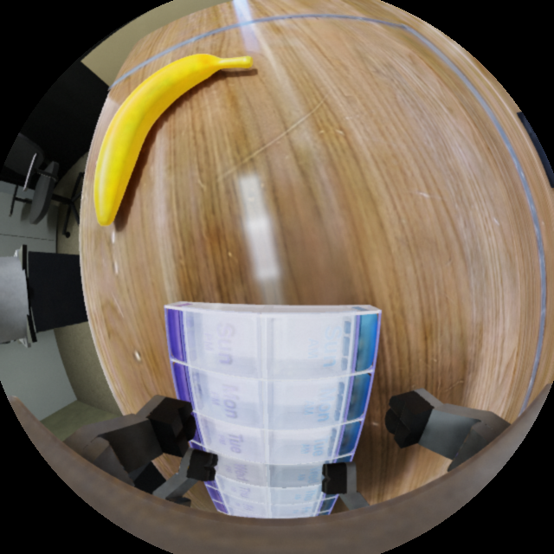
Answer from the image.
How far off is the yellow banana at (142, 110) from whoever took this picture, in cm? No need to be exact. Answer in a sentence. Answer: It's 9cm away.
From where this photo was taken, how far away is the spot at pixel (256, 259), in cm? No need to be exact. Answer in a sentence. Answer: The spot at pixel (256, 259) sits about 11cm away.
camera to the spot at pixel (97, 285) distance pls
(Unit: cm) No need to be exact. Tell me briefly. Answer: 12cm or so.
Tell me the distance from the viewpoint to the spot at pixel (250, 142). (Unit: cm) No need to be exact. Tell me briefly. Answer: Depth: 11cm.
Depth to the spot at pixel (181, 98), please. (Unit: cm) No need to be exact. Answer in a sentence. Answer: It's 11cm away.
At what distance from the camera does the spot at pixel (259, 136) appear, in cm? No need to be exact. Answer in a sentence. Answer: The spot at pixel (259, 136) sits about 11cm away.
